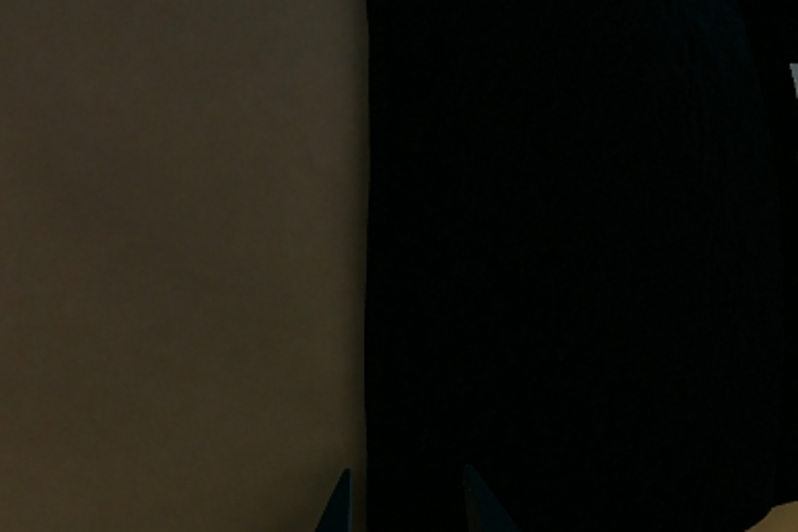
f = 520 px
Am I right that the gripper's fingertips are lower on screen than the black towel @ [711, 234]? Yes.
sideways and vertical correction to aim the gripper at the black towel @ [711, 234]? Go 13.4 centimeters right and 3.7 centimeters up.
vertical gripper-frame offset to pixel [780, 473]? You need 9.2 centimeters down.
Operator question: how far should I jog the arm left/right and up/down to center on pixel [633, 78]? Adjust 9.3 centimeters right and 9.8 centimeters up.
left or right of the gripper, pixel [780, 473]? It's right for pixel [780, 473].
